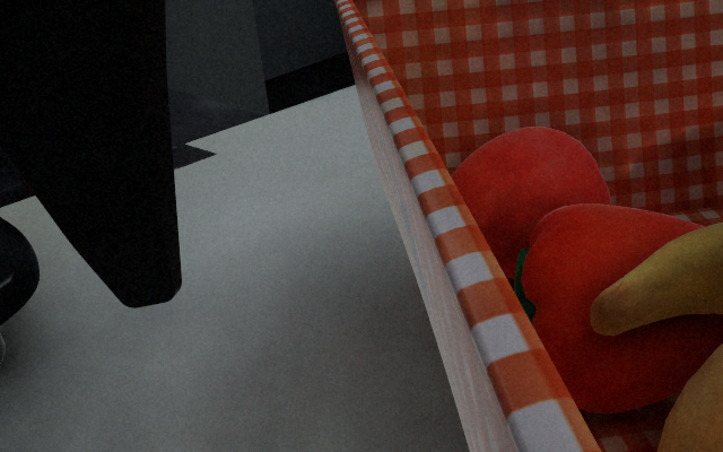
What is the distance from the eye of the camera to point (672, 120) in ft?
0.813

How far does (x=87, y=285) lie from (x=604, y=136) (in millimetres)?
200

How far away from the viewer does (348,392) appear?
201 mm

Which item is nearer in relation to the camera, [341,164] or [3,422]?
[3,422]

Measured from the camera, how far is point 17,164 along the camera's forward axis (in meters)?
0.126

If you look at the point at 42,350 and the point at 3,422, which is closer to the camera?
the point at 3,422

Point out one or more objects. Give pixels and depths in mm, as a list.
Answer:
- banana plush (672, 267): 126 mm

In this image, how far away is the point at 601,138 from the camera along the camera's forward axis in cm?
24.7

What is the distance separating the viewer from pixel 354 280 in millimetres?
257

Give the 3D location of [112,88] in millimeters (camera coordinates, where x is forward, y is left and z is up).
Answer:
(119, 42, 23)

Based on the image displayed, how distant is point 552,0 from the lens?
23.7cm

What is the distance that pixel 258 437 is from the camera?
0.617 ft

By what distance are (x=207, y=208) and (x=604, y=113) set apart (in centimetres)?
17.9

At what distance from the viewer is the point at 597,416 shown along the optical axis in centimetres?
17.2

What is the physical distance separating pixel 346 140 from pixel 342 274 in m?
0.149

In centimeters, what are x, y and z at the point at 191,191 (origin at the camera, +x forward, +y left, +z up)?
(34.9, 8.4, 1.7)

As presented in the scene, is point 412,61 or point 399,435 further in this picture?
point 412,61

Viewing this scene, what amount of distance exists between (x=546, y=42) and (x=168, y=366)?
163 millimetres
